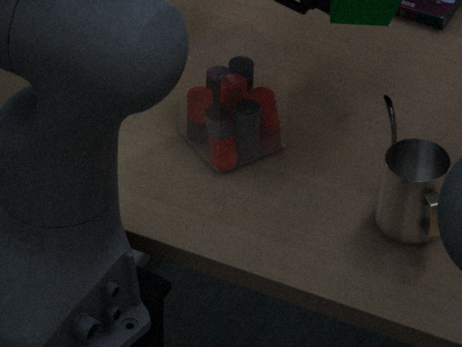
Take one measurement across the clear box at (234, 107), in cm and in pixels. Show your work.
Actual size ≈ 14.6 cm
Edges: (234, 26), (234, 168)
Size in the image = 168 − 26 = 142 px
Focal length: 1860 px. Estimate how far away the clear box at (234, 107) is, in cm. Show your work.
Depth = focal length × actual size ÷ size in the image = 1860 × 14.6 ÷ 142 = 191.2 cm
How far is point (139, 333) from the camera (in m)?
1.738
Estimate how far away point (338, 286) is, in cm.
179.7
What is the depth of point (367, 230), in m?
1.856
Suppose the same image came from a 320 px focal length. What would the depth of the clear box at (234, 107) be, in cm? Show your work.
Depth = focal length × actual size ÷ size in the image = 320 × 14.6 ÷ 142 = 32.9 cm
